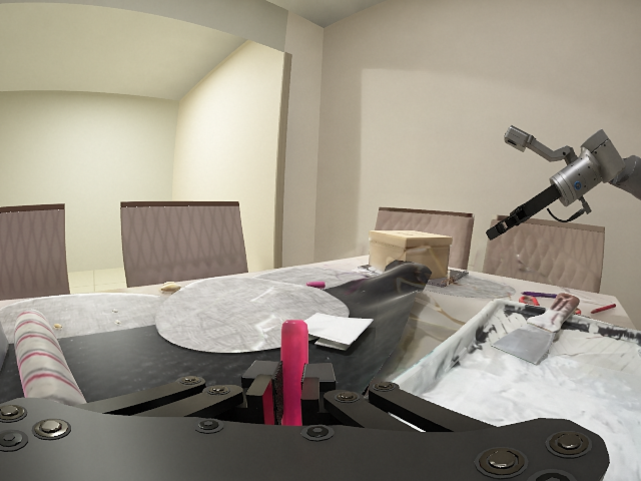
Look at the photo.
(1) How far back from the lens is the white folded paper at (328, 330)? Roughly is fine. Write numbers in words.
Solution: Thirty-nine centimetres.
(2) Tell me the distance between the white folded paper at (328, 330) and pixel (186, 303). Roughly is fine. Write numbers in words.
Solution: Twenty-eight centimetres.
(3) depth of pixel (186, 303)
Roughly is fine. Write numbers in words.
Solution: Forty-nine centimetres.
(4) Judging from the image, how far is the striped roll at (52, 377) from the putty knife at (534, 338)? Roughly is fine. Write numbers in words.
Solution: Forty-nine centimetres.
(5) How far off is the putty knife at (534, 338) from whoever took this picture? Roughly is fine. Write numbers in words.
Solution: Twenty-eight centimetres.
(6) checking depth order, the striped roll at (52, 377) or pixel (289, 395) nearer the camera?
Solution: Pixel (289, 395).
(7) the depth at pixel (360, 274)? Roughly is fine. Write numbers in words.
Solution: Eighty centimetres.
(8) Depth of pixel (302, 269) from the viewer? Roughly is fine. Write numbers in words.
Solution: Eighty-three centimetres.
